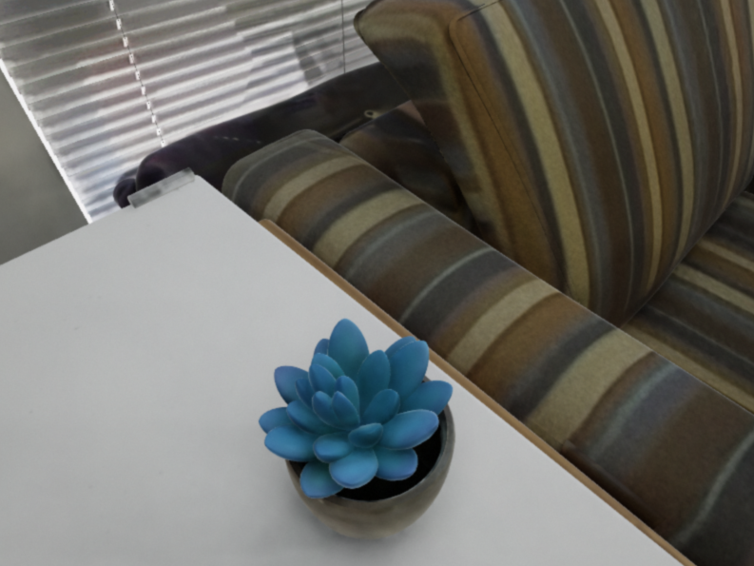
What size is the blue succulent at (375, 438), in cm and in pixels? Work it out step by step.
Actual span ≈ 6.5 cm
Edge pixels: (314, 348), (425, 511)
Apparent span = √((425 − 314)² + (511 − 348)²) = 197 px
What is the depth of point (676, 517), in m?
0.262
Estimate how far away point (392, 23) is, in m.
0.381
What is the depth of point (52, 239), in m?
0.691
